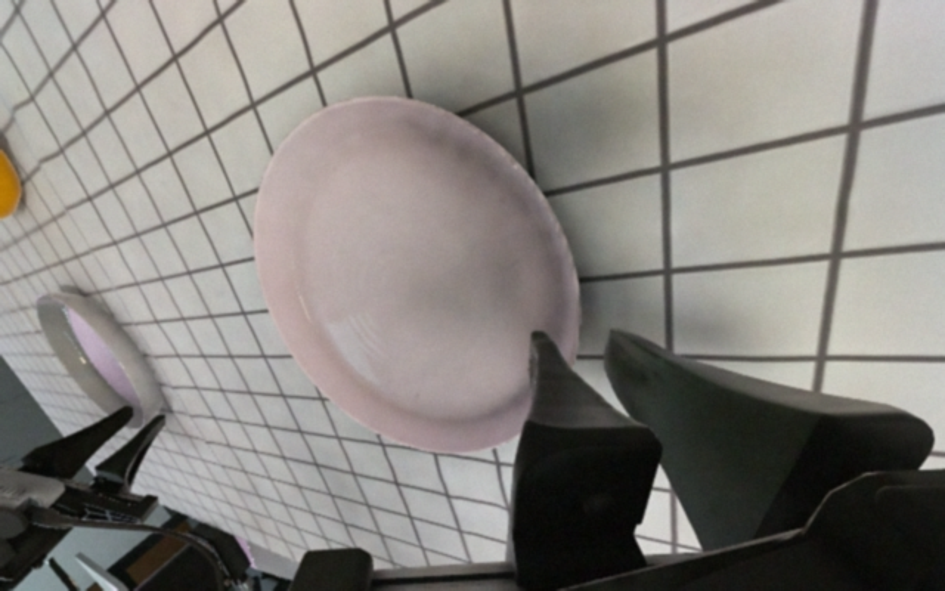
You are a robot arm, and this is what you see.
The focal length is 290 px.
For a straight-on approach to the spot at column 192, row 192, shift the end effector 23.3 cm to the left and 5.8 cm up.
For a straight-on approach to the pink plate @ column 424, row 213, shift the end effector 6.5 cm to the left and 5.1 cm up.
For a straight-on approach to the spot at column 405, row 373, shift the end effector 8.4 cm to the left and 4.9 cm down.
To bring the tool in line with the spot at column 414, row 346, nudge it left.
For the fingertips to be even with the pink plate @ column 424, row 213, the arm must advance 4.6 cm.
